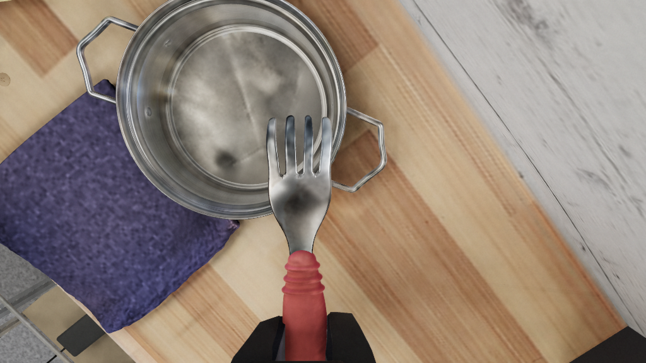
Is point [489, 186] nearer to the camera than the fork at [302, 321], or the other way round?
fork at [302, 321]

hey which is further back, point [322, 84] or point [551, 350]
point [551, 350]

Which one is more distant from the lens: point [94, 48] or point [344, 330]?
point [94, 48]

point [381, 25] further than 8.8 cm from cam
Yes.

For this image, determine the depth of point [395, 215]. Measure in centimeters. Roughly is fine. Digits only.
19

